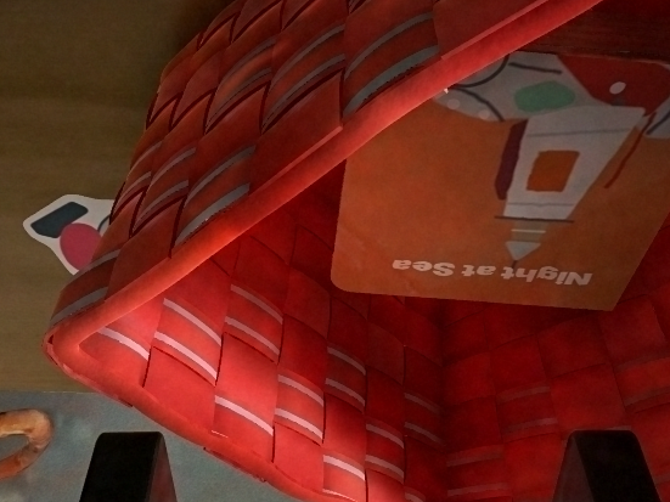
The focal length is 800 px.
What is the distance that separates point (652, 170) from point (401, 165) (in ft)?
0.17

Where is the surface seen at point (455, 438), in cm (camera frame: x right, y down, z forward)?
(3.3, 5.2, 22.3)

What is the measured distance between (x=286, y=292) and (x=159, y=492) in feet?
0.36

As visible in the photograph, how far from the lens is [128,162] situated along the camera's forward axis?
221mm

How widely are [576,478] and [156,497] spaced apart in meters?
0.05

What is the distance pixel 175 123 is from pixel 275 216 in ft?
0.19

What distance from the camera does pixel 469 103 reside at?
0.15 m

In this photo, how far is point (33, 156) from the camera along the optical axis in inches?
8.65

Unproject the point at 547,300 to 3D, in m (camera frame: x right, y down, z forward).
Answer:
(0.052, 0.012, 0.194)

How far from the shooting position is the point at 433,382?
23.3 centimetres

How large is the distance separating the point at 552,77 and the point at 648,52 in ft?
0.06

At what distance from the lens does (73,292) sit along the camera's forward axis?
13.5cm

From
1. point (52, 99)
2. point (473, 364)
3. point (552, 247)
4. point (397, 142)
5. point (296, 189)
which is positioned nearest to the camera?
point (296, 189)

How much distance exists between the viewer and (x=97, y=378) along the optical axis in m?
0.14

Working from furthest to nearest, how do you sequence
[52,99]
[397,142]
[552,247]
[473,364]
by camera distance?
1. [473,364]
2. [52,99]
3. [552,247]
4. [397,142]

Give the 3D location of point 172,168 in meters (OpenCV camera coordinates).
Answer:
(-0.028, -0.014, 0.136)

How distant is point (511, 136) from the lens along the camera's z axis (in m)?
0.16

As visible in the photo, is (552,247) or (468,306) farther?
(468,306)

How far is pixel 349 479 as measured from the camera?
0.19 meters

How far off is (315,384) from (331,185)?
56 mm

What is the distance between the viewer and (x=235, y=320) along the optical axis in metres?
0.18

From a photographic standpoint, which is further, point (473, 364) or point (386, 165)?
point (473, 364)

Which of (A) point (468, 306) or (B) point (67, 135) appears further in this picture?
(A) point (468, 306)
